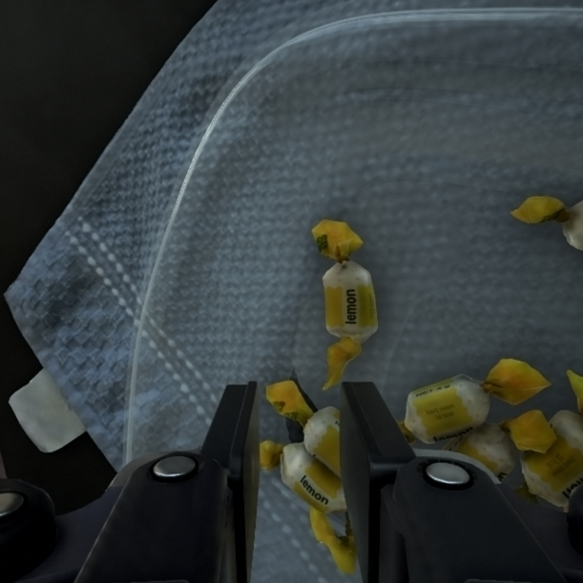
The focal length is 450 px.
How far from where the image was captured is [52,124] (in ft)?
0.618

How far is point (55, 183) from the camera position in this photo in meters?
0.192

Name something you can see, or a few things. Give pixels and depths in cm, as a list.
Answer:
- sweet (347, 301): 13.5 cm

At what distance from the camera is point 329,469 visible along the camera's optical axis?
14.8 cm

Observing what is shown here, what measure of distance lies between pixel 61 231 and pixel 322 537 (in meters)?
0.155

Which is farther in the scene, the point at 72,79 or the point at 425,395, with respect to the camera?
the point at 72,79

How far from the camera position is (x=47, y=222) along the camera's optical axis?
0.198 m

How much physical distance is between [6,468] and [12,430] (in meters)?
0.024

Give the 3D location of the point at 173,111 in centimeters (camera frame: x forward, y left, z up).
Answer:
(15.9, 4.2, 6.5)

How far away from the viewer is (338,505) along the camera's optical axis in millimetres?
147

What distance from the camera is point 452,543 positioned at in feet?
0.137

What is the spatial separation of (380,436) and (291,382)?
8.4 cm

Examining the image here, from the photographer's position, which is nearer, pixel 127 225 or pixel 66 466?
pixel 127 225

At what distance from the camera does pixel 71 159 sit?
7.38 inches

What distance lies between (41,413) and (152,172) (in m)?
0.129

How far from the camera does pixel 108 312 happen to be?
0.187 metres

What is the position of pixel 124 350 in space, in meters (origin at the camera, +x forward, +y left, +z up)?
(0.185, 0.070, -0.025)
